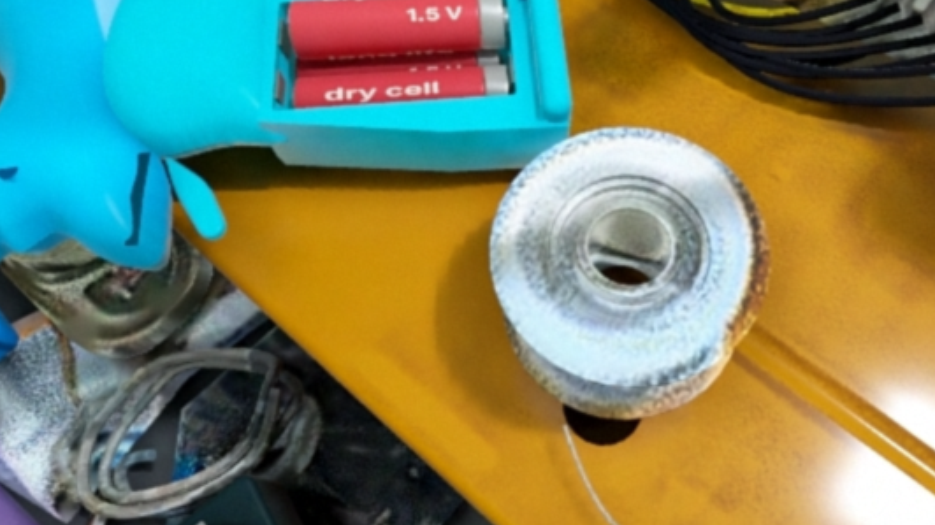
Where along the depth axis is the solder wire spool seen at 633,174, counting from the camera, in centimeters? 15.7
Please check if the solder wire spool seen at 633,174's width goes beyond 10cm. Nope.
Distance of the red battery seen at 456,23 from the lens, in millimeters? 179
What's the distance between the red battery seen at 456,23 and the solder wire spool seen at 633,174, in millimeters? 58
